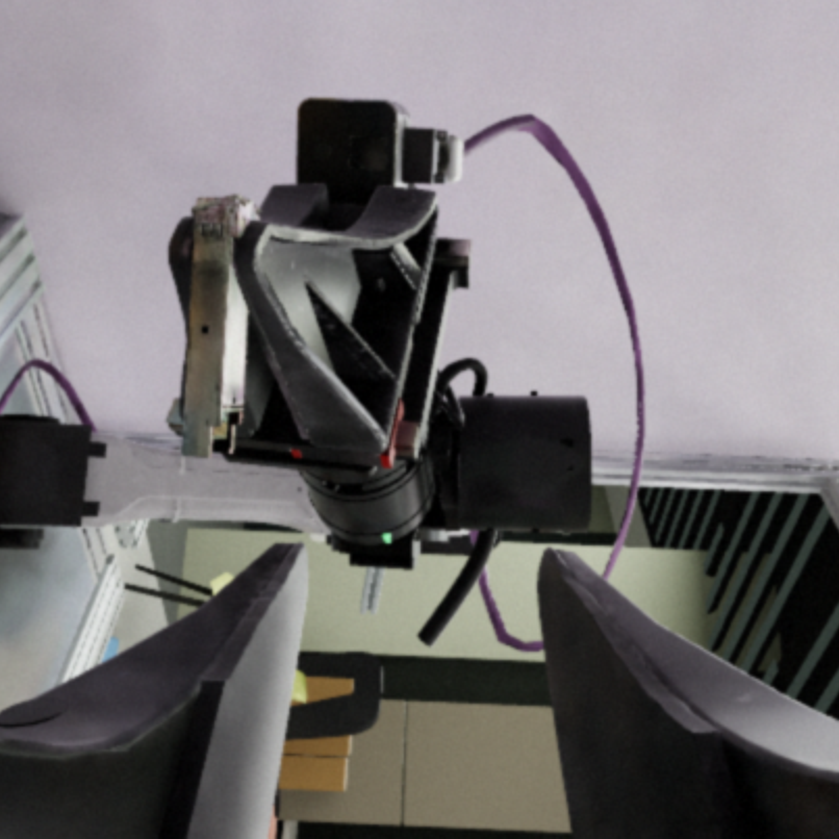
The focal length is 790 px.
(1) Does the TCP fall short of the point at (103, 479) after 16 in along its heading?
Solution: no
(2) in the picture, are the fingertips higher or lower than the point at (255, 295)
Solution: lower
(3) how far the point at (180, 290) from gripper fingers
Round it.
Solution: roughly 3 in
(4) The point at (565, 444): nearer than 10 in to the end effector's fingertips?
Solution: yes
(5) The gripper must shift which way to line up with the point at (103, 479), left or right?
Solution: left
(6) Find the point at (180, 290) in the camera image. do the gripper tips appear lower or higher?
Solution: lower
